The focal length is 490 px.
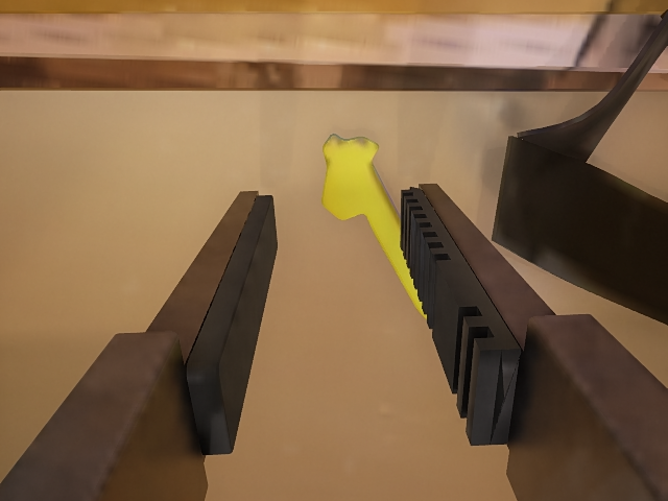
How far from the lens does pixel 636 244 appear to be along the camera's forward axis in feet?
0.363

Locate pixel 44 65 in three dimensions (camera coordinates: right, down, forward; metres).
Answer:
(-0.065, -0.041, 0.109)

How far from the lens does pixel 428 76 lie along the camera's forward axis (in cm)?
10.9

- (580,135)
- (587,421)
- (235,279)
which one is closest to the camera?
(587,421)

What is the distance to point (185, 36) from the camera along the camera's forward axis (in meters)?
0.106

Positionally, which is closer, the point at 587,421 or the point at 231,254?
the point at 587,421

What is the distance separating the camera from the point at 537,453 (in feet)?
0.142

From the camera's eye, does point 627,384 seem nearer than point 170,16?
Yes

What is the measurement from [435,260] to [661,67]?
0.264 ft

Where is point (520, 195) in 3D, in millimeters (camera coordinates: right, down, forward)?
(38, -11, 100)

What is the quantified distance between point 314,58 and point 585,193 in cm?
6.7

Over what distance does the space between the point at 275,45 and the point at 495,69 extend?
0.049 m

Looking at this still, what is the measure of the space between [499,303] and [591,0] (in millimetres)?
86

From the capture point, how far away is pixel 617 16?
0.105 m

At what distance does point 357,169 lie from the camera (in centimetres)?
11.0

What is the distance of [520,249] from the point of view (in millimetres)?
103

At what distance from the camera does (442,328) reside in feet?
0.204
